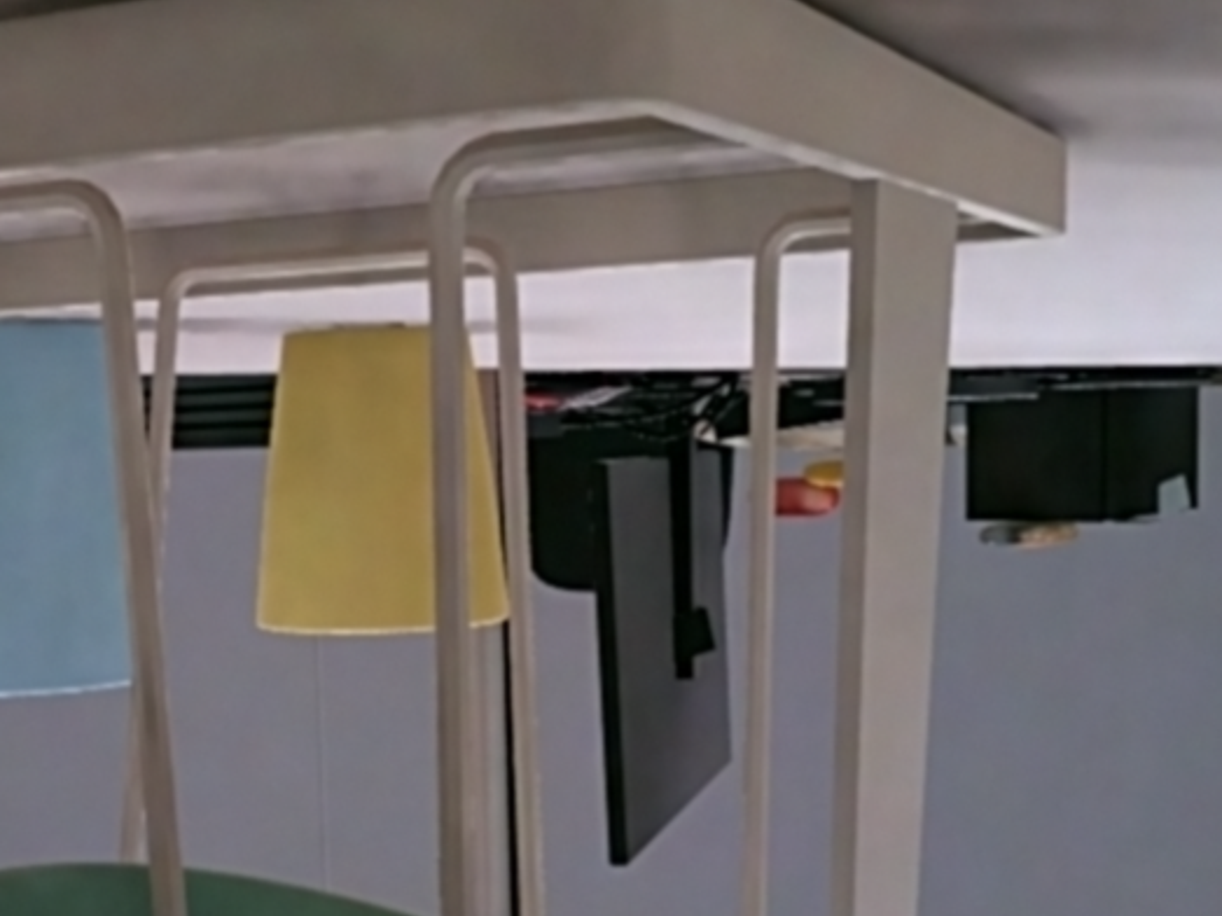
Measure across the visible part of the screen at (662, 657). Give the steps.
True span ≈ 32.2 cm
Opposite edges: (653, 456), (671, 822)
Span in pixels = √((671 − 653)² + (822 − 456)²) = 366 px
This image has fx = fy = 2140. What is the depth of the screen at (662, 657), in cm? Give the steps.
Distance = focal length × true span ÷ span in pixels = 2140 × 32.2 ÷ 366 = 188.3 cm
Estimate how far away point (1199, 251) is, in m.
0.407
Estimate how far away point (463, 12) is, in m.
0.121
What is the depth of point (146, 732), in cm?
16.8
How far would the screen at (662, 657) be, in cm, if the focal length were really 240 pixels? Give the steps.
Distance = focal length × true span ÷ span in pixels = 240 × 32.2 ÷ 366 = 21.1 cm
